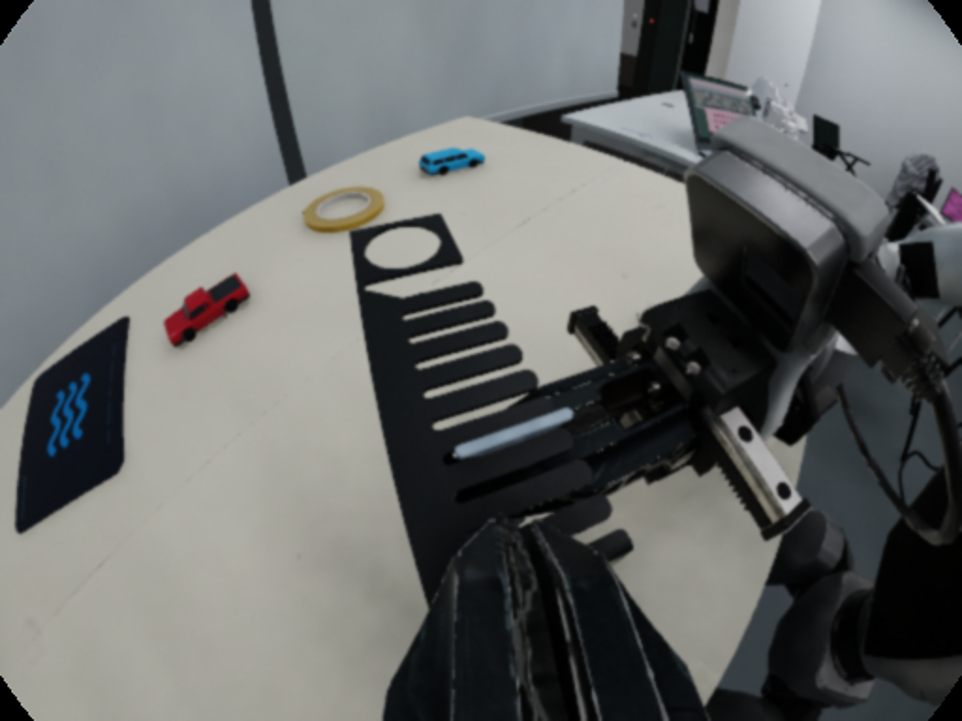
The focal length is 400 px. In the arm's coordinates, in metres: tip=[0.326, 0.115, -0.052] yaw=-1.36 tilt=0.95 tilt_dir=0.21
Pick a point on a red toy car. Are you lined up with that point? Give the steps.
Red toy car: pixel (203, 303)
Where the gripper would land if it went straight down: (514, 537)
Offset right in the image: about -0.301 m
Offset up in the image: about 0.245 m
Image right, in the arm's axes = (cos(yaw), sin(yaw)) = (cos(-1.36), sin(-1.36)) = (0.209, -0.978)
Image up, in the arm's axes = (-sin(yaw), cos(yaw)) = (0.978, 0.209)
Move = offset right * image right + offset up * image up = -0.301 * (0.209, -0.978) + 0.245 * (0.978, 0.209) = (0.177, 0.346) m
Target = tip + move = (0.326, 0.115) + (0.177, 0.346) = (0.503, 0.461) m
Length of the move = sqrt(0.177^2 + 0.346^2) = 0.389 m
Lined up (within 0.02 m)? 0.389 >= 0.02, so no
